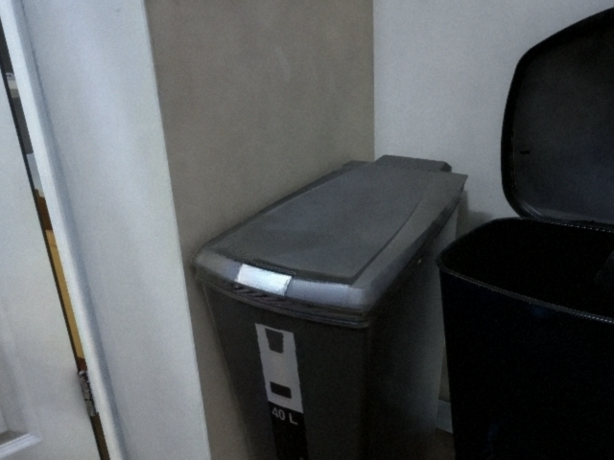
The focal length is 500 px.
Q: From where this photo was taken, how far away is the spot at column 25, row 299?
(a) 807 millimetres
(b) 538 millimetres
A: a
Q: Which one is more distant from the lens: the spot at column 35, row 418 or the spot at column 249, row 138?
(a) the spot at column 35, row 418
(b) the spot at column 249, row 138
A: a
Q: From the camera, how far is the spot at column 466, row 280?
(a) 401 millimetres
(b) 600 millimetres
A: b
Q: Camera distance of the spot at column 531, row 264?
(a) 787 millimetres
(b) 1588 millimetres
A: a
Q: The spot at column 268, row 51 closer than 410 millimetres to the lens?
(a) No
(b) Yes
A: a
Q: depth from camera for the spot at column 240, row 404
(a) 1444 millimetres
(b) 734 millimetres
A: b
